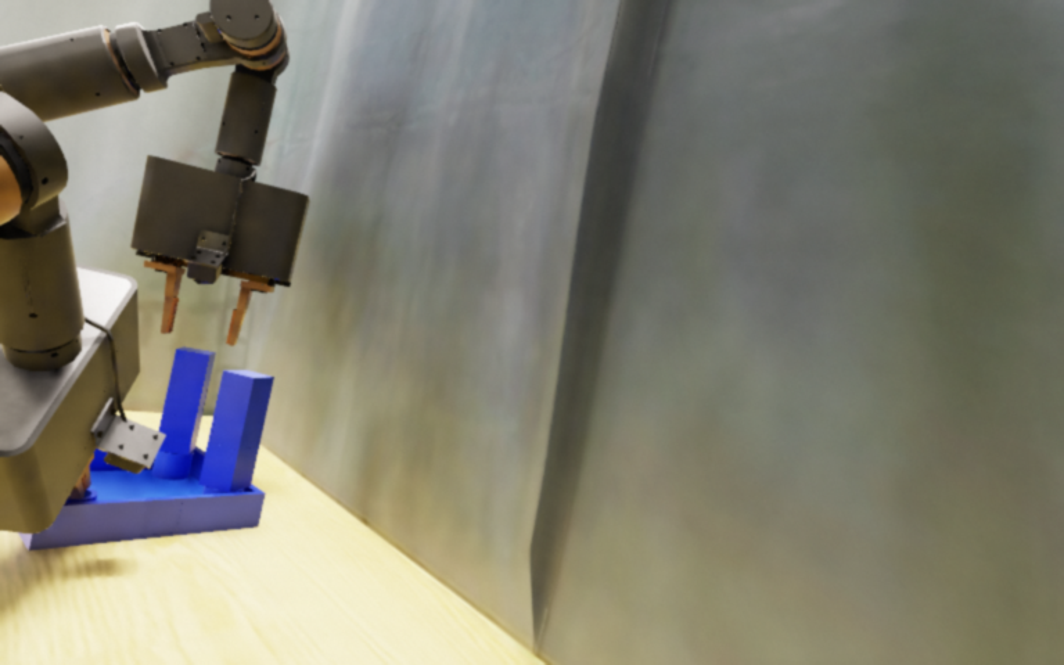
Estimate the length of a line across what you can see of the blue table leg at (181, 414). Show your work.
True size: about 10.1 cm
Edges: (174, 452), (196, 349)
Size in pixels = sqrt((196 - 174)^2 + (452 - 349)^2) = 105 px
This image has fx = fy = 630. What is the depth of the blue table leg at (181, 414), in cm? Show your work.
Depth = focal length * true size / size in pixels = 630 * 10.1 / 105 = 60.6 cm
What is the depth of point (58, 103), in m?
0.53
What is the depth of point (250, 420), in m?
0.53
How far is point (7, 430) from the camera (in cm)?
32.3
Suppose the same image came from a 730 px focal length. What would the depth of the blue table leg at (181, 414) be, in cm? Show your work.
Depth = focal length * true size / size in pixels = 730 * 10.1 / 105 = 70.2 cm
